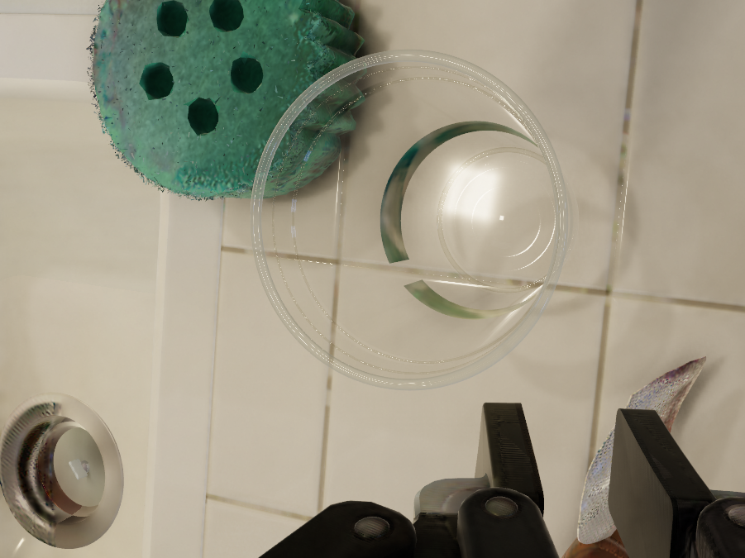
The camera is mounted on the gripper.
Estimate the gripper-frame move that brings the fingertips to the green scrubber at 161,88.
5.1 in to the left, 2.2 in up, 8.2 in forward

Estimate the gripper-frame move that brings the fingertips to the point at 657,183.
2.3 in to the right, 1.0 in up, 6.4 in forward

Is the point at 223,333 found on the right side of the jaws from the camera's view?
No

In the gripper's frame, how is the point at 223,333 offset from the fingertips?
4.4 in to the left, 2.0 in down, 8.4 in forward

